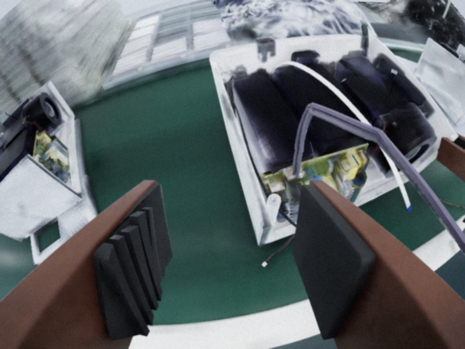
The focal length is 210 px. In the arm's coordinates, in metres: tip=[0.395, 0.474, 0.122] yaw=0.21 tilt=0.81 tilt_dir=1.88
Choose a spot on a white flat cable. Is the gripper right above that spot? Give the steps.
White flat cable: at (319, 77)
Where the gripper would land: (248, 264)
Offset right in the image: about 0.075 m
Offset up in the image: about 0.145 m
Image right, in the arm's axes = (cos(yaw), sin(yaw)) = (cos(0.21), sin(0.21)) = (0.978, 0.208)
Image up, in the arm's axes = (-sin(yaw), cos(yaw)) = (-0.208, 0.978)
Move = offset right * image right + offset up * image up = 0.075 * (0.978, 0.208) + 0.145 * (-0.208, 0.978) = (0.043, 0.157) m
New position = tip + move = (0.395, 0.474) + (0.043, 0.157) = (0.438, 0.631) m
Length of the move = sqrt(0.043^2 + 0.157^2) = 0.163 m
Lined up (within 0.02 m)? 0.163 >= 0.02, so no
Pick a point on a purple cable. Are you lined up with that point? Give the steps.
Purple cable: at (366, 129)
Where the gripper would land: (248, 264)
Offset right in the image: about 0.056 m
Offset up in the image: about 0.036 m
Image right, in the arm's axes = (cos(yaw), sin(yaw)) = (cos(0.21), sin(0.21)) = (0.978, 0.208)
Image up, in the arm's axes = (-sin(yaw), cos(yaw)) = (-0.208, 0.978)
Move = offset right * image right + offset up * image up = 0.056 * (0.978, 0.208) + 0.036 * (-0.208, 0.978) = (0.047, 0.047) m
New position = tip + move = (0.395, 0.474) + (0.047, 0.047) = (0.442, 0.521) m
Length of the move = sqrt(0.047^2 + 0.047^2) = 0.066 m
Lined up (within 0.02 m)? 0.066 >= 0.02, so no
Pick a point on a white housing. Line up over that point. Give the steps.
White housing: at (23, 191)
Where the gripper would land: (248, 264)
Offset right in the image: about -0.265 m
Offset up in the image: about 0.045 m
Image right, in the arm's axes = (cos(yaw), sin(yaw)) = (cos(0.21), sin(0.21)) = (0.978, 0.208)
Image up, in the arm's axes = (-sin(yaw), cos(yaw)) = (-0.208, 0.978)
Move = offset right * image right + offset up * image up = -0.265 * (0.978, 0.208) + 0.045 * (-0.208, 0.978) = (-0.269, -0.011) m
New position = tip + move = (0.395, 0.474) + (-0.269, -0.011) = (0.126, 0.463) m
Length of the move = sqrt((-0.269)^2 + (-0.011)^2) = 0.269 m
Lined up before moving (within 0.02 m)? 0.269 >= 0.02, so no
